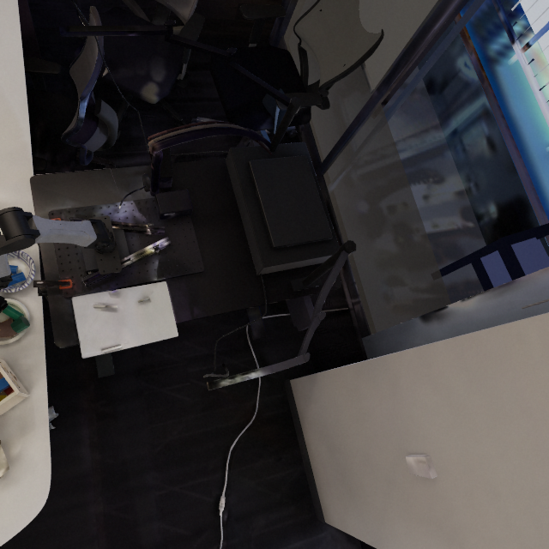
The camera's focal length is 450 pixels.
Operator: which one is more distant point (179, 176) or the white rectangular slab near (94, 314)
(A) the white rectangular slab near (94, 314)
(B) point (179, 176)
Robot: (B)
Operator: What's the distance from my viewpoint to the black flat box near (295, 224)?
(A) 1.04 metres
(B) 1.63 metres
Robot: (B)
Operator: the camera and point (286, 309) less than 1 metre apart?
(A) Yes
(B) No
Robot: (B)
